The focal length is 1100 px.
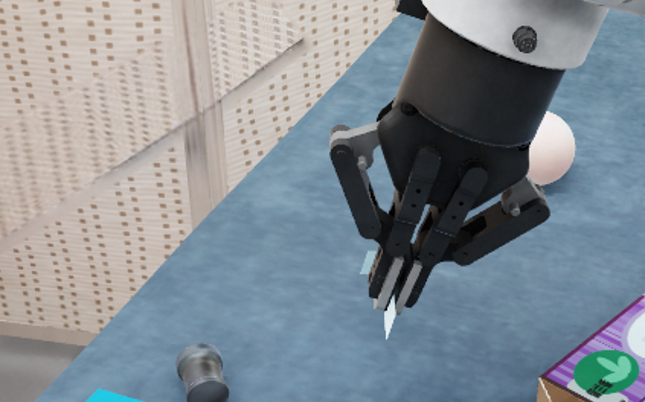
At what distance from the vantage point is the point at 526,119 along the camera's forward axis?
54.0cm

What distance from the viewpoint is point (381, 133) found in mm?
568

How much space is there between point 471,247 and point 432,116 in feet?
0.300

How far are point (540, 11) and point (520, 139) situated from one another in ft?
0.240

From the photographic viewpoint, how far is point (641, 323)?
0.680m

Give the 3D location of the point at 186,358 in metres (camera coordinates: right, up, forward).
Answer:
(-0.084, -0.098, 0.690)

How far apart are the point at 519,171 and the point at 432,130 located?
2.07 inches

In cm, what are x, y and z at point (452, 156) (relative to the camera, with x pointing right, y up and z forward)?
(6.7, 2.3, 57.2)

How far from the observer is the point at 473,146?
0.569 meters

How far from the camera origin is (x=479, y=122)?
534 mm

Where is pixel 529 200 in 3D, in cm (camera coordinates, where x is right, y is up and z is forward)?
(11.2, 0.1, 59.1)

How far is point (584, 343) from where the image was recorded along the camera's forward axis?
0.665 meters

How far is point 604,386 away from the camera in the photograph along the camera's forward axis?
2.068ft

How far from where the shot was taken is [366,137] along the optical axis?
57.5 centimetres

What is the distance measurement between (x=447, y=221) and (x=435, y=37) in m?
0.103

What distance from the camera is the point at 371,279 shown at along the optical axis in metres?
0.617

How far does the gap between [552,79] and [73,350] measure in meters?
1.550
